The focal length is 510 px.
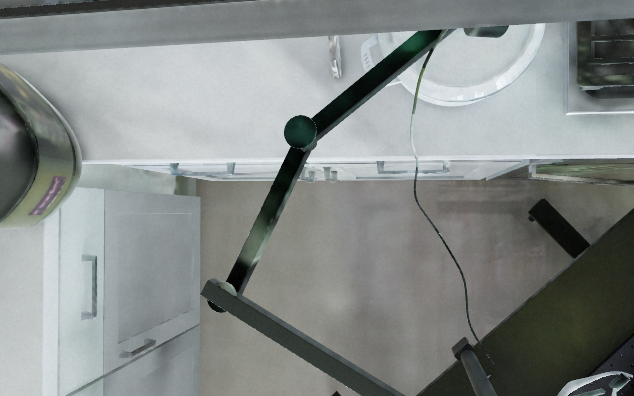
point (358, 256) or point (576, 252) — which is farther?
point (358, 256)

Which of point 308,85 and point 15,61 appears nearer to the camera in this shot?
point 308,85

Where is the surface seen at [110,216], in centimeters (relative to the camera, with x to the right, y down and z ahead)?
(-50.5, 4.6, 125.0)

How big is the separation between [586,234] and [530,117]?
104.4cm

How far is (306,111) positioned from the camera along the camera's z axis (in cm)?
91.3

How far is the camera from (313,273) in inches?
72.96

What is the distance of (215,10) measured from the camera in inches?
13.38

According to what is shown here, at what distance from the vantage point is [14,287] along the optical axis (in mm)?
1001

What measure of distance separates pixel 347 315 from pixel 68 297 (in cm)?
100.0

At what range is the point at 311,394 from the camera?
1.841 metres

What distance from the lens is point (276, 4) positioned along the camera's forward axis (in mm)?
330

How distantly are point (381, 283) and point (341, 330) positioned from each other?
223mm

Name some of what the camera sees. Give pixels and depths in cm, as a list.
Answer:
- hob grate (581, 71): 79.5 cm

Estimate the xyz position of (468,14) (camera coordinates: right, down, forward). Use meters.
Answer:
(0.101, -0.123, 0.347)

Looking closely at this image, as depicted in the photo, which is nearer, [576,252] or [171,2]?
[171,2]

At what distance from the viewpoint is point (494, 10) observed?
341 millimetres

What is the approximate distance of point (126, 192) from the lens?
1.324 meters

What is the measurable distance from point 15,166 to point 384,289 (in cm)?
127.5
